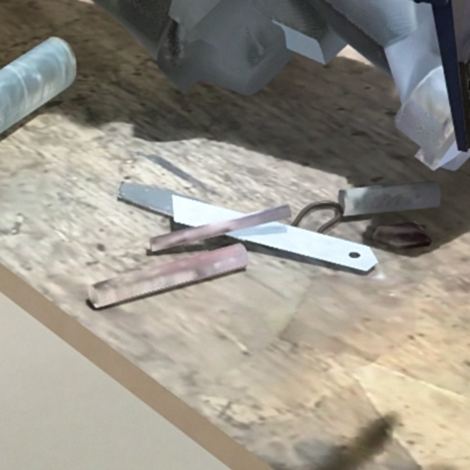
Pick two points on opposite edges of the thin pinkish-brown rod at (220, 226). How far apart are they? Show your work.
True size: about 6.2 cm
Endpoints: (149, 244), (290, 210)
Size in pixels = sqrt((290 - 149)^2 + (244 - 210)^2) = 145 px
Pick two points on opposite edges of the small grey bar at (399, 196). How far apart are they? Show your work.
True size: about 4.4 cm
Endpoints: (338, 203), (439, 193)
Size in pixels = sqrt((439 - 338)^2 + (203 - 193)^2) = 101 px
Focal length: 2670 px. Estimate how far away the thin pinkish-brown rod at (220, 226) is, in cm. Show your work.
Distance = focal length * true size / size in pixels = 2670 * 6.2 / 145 = 114.2 cm
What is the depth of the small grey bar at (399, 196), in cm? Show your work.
Distance = focal length * true size / size in pixels = 2670 * 4.4 / 101 = 116.3 cm
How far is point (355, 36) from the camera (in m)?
1.18
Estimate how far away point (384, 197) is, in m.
1.16
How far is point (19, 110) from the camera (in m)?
1.23
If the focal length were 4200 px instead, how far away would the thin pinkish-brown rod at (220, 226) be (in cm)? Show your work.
Distance = focal length * true size / size in pixels = 4200 * 6.2 / 145 = 179.6 cm
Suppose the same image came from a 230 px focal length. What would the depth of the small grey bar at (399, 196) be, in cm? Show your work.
Distance = focal length * true size / size in pixels = 230 * 4.4 / 101 = 10.0 cm
